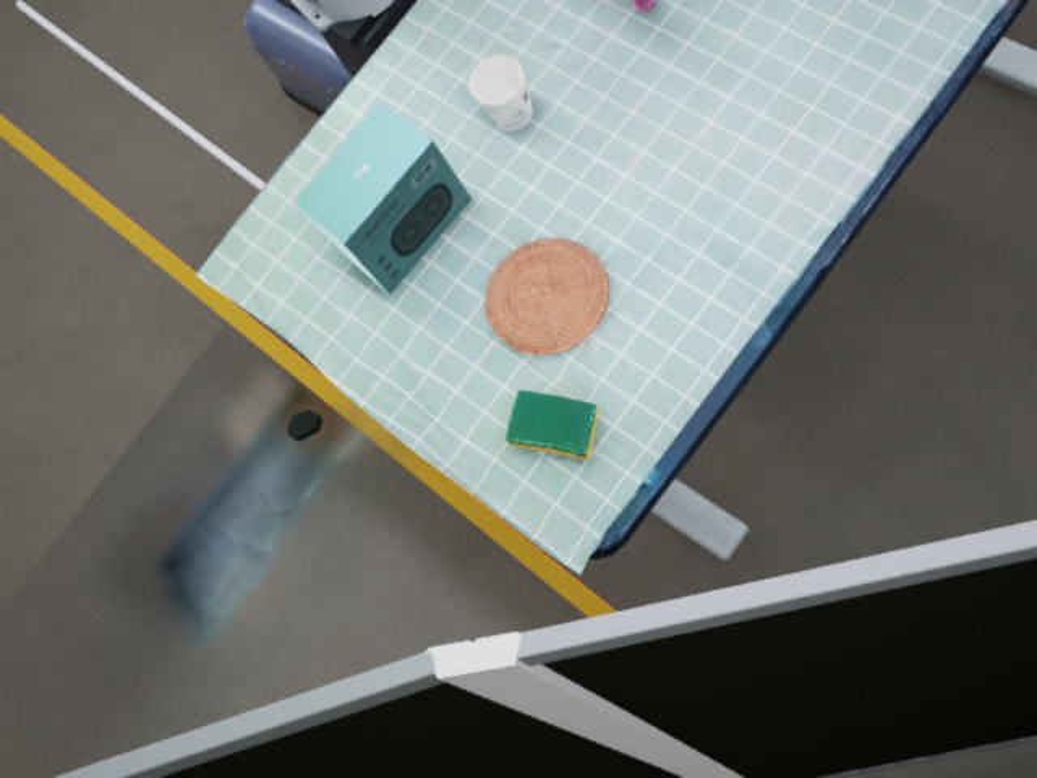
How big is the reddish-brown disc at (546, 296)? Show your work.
Physical span ≈ 15.7 cm
Endpoints: (486, 296), (608, 296)
Span in the image = 608 - 486 = 122 px
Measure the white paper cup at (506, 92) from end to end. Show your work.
Physical span ≈ 9.5 cm
Endpoints: (481, 62), (529, 118)
Span in the image = √((529 - 481)² + (118 - 62)²) = 74 px
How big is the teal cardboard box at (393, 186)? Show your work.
Physical span ≈ 17.4 cm
Endpoints: (340, 249), (433, 141)
Span in the image = √((433 - 340)² + (249 - 141)²) = 143 px
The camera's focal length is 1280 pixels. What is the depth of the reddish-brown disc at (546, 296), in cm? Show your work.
Distance = focal length · physical span / span in the image = 1280 · 15.7 / 122 = 164.7 cm
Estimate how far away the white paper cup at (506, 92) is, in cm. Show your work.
Distance = focal length · physical span / span in the image = 1280 · 9.5 / 74 = 164.3 cm
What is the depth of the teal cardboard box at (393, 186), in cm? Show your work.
Distance = focal length · physical span / span in the image = 1280 · 17.4 / 143 = 155.7 cm
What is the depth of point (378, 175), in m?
1.54
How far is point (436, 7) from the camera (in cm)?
179.6
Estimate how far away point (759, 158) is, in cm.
157.9
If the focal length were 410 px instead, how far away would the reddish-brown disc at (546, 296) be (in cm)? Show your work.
Distance = focal length · physical span / span in the image = 410 · 15.7 / 122 = 52.8 cm
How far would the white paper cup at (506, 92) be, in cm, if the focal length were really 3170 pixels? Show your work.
Distance = focal length · physical span / span in the image = 3170 · 9.5 / 74 = 407.0 cm
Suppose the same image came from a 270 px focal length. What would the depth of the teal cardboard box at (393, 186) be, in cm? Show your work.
Distance = focal length · physical span / span in the image = 270 · 17.4 / 143 = 32.9 cm
